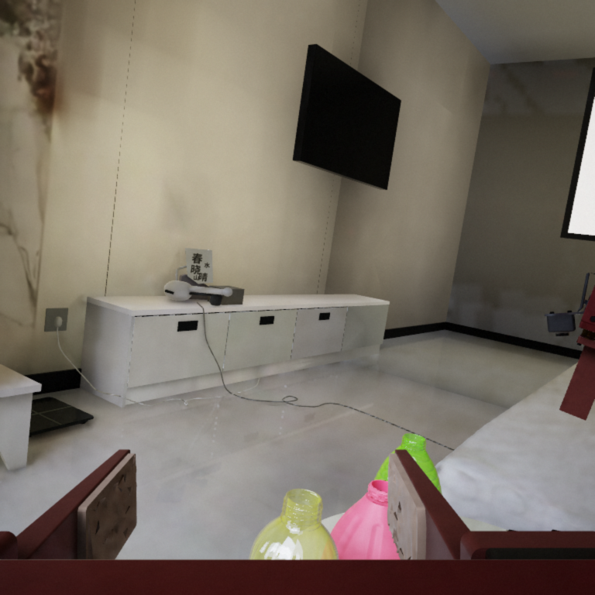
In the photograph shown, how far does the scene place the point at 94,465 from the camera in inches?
62.64

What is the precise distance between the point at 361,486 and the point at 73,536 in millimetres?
1687

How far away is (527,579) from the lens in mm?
79

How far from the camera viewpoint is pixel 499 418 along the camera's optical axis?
1147 millimetres

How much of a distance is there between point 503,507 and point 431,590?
82.3 cm

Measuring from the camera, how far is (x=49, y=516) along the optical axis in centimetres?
12.0

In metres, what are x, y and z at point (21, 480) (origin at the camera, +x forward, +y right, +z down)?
(1.446, -0.732, 0.486)

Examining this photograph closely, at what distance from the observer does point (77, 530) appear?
0.126 meters

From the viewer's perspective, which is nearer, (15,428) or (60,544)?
(60,544)

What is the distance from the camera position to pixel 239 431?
2.010 meters

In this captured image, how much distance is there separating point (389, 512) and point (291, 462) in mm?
1712

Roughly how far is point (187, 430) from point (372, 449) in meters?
0.681

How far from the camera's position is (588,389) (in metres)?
0.503

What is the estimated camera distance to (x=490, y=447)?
972mm

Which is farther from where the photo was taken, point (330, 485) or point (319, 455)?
point (319, 455)

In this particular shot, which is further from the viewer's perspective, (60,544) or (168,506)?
(168,506)

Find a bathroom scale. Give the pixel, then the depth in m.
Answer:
(53,414), 1.861 m

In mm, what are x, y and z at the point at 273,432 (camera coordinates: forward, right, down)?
(2052, -89, 508)
